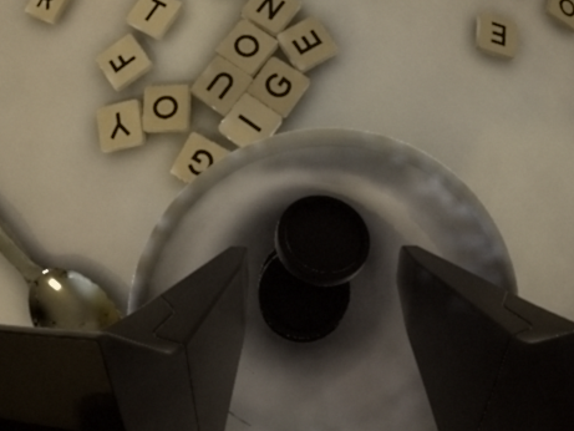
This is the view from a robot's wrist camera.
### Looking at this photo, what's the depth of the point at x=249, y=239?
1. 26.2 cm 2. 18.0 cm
2. 18.0 cm

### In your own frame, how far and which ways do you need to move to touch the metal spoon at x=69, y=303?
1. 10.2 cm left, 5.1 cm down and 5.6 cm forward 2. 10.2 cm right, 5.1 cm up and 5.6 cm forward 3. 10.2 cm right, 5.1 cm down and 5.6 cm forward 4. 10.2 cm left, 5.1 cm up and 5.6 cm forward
1. 10.2 cm left, 5.1 cm down and 5.6 cm forward

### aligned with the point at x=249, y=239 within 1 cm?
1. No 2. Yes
1. No

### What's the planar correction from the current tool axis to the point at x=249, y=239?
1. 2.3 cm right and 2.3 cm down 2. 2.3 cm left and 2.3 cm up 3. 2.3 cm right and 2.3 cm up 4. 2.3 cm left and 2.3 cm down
4. 2.3 cm left and 2.3 cm down

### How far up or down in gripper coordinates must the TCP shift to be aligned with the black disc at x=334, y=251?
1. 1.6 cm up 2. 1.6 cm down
2. 1.6 cm down

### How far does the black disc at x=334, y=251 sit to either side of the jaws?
0.7 cm right

